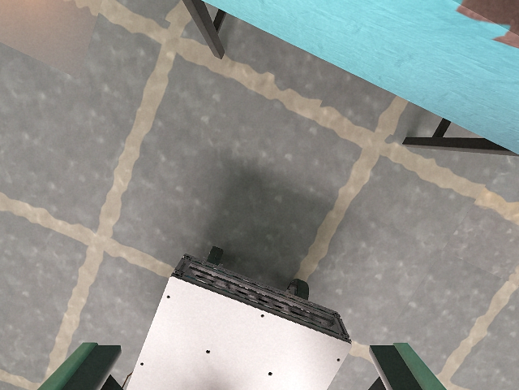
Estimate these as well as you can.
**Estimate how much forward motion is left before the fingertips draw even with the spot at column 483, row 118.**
10.1 inches.

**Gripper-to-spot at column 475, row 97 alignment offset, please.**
9.2 inches to the right and 4.4 inches up, then it's aligned.

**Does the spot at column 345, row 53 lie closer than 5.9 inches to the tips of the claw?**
No

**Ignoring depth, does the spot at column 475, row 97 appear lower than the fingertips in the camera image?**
No.

